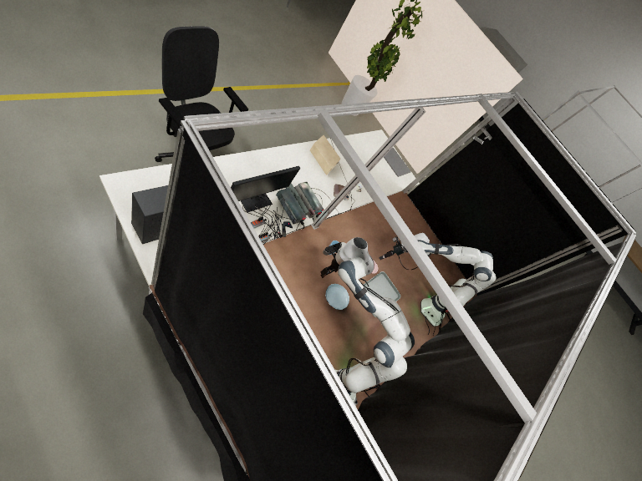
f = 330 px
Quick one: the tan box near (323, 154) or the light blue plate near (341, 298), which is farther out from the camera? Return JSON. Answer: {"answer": "tan box"}
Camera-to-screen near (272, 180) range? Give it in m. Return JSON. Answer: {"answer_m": 2.22}
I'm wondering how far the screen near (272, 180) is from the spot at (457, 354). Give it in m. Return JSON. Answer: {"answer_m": 1.57}
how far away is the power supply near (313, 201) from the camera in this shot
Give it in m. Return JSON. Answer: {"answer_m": 2.55}
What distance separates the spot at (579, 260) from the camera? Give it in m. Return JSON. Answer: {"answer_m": 2.26}
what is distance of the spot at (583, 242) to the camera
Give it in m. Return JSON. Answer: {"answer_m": 2.28}
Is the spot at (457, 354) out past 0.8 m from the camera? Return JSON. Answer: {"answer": true}
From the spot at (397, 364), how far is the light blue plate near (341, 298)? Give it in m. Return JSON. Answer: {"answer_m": 0.86}
